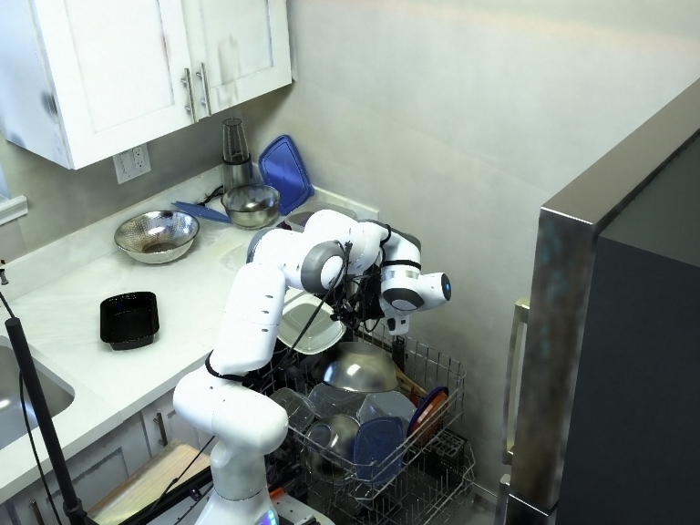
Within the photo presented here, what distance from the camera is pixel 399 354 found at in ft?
8.116

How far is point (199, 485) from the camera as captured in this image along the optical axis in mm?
1858

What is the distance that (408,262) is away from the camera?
1864mm

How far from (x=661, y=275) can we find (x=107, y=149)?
1447mm

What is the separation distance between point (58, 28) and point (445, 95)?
96.7 centimetres

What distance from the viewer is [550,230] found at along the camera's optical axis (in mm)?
1083

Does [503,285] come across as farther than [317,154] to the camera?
No

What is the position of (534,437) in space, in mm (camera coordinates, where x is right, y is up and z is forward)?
(301, -285, 1285)

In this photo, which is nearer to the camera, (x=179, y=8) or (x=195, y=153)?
(x=179, y=8)

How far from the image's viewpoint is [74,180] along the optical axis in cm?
234.6

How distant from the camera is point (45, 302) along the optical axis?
2.289 metres

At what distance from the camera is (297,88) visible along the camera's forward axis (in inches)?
96.95

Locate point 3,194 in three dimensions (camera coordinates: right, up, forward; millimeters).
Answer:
(-984, 193, 2235)

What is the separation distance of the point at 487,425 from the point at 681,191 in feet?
5.150

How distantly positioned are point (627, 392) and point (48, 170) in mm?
1766

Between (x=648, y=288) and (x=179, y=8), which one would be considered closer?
(x=648, y=288)

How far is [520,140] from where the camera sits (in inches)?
78.55
